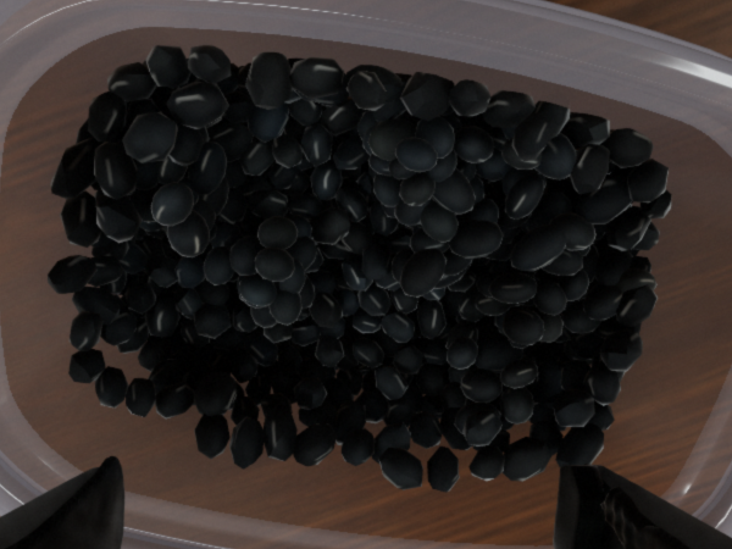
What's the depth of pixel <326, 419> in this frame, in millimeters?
155 millimeters
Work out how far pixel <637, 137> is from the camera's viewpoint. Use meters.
0.128 meters
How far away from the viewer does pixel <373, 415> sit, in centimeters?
16.2 centimeters
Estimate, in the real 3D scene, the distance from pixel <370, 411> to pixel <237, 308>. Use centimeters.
4.4 centimeters
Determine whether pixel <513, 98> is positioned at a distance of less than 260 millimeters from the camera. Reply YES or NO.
YES
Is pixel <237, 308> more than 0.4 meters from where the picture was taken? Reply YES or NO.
NO
